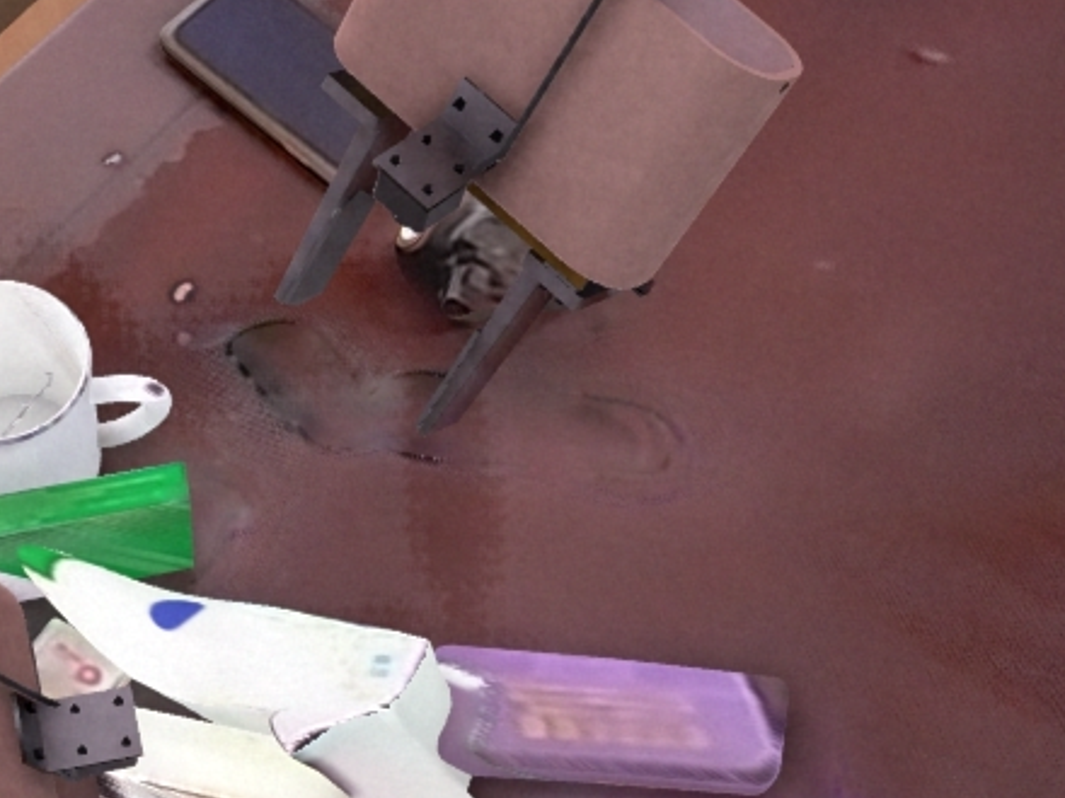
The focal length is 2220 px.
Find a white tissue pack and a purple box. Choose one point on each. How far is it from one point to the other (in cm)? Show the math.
White tissue pack: pixel (233, 651), depth ≈ 99.5 cm
Purple box: pixel (686, 743), depth ≈ 102.2 cm
Difference across the image ≈ 21.0 cm
Depth difference = 102.2 − 99.5 = 2.7 cm
Distance = √(difference across the image² + depth difference²) = √(21.0² + 2.7²) = 21.2 cm
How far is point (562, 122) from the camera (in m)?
0.76
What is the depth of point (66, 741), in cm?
80.4
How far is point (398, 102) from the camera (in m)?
0.80
